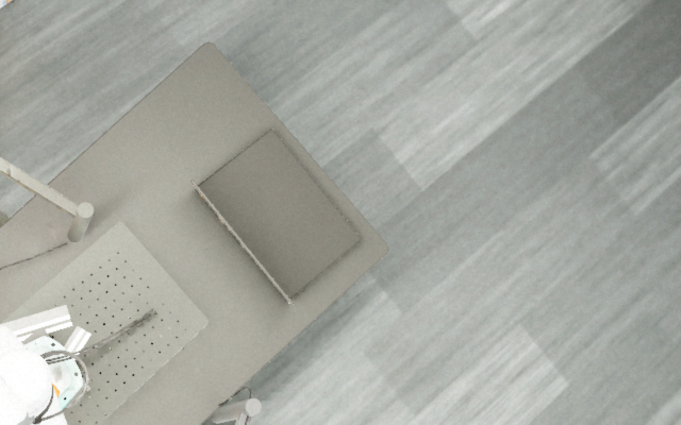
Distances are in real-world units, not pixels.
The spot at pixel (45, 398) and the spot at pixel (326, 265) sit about 96 centimetres from each other.
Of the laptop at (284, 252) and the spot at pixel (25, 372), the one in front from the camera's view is the spot at pixel (25, 372).
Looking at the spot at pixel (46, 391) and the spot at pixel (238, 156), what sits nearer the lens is the spot at pixel (46, 391).
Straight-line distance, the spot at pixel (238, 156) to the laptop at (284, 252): 25 centimetres.
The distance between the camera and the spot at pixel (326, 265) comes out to 292 centimetres.
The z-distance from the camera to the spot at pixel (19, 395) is 202 centimetres.
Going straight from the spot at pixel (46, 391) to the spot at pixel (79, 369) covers 60 centimetres.
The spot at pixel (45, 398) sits 211 centimetres from the camera.
